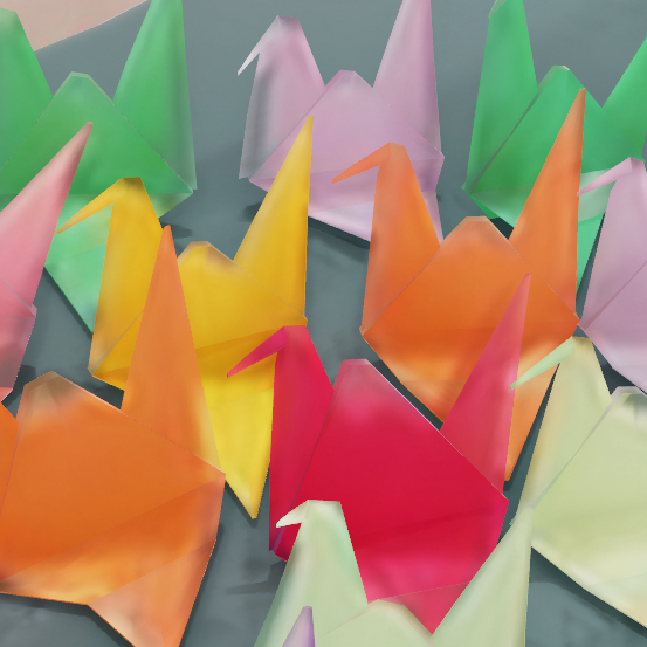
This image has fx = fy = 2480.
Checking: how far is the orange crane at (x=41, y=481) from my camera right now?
34.9 cm
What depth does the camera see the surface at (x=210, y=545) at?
36.2 cm
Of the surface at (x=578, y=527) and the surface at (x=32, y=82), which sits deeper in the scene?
the surface at (x=32, y=82)
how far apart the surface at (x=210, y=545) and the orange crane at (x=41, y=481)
2.9 cm
